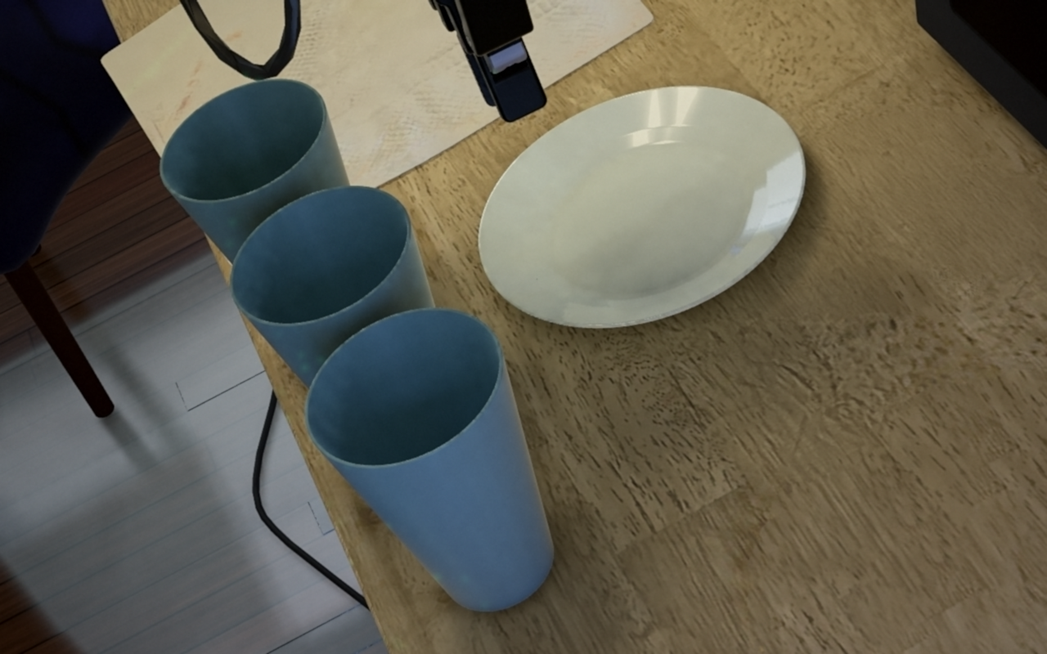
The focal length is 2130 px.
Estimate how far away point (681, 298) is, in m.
1.030
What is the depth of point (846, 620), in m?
0.890
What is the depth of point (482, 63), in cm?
92.6
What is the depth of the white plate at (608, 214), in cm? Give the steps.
True size ≈ 17.2 cm
Edges: (485, 274), (798, 140)
Size in pixels = √((798 − 485)² + (274 − 140)²) = 340 px
Distance from the camera = focal length × true size / size in pixels = 2130 × 17.2 / 340 = 107.8 cm
